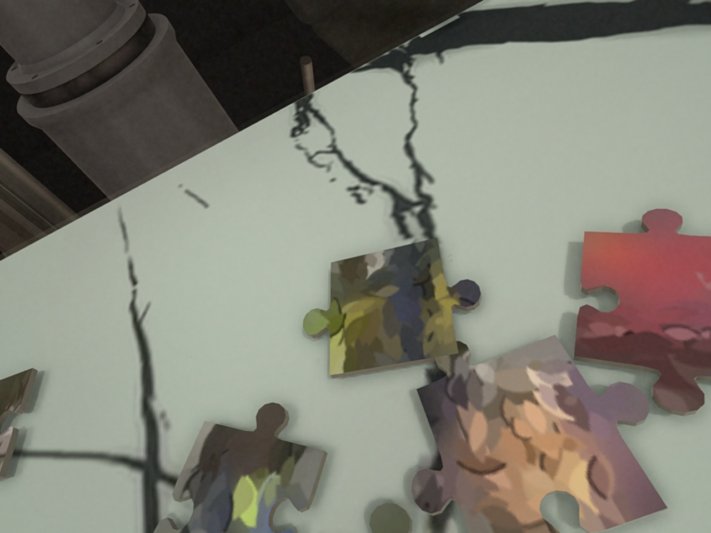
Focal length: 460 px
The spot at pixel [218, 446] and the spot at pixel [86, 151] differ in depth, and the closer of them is the spot at pixel [218, 446].
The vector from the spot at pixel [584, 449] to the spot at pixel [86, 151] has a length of 462 mm.
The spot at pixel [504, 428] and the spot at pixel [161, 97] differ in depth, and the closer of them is the spot at pixel [504, 428].
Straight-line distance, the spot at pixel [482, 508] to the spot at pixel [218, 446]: 57 mm.
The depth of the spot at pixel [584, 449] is 78 mm.
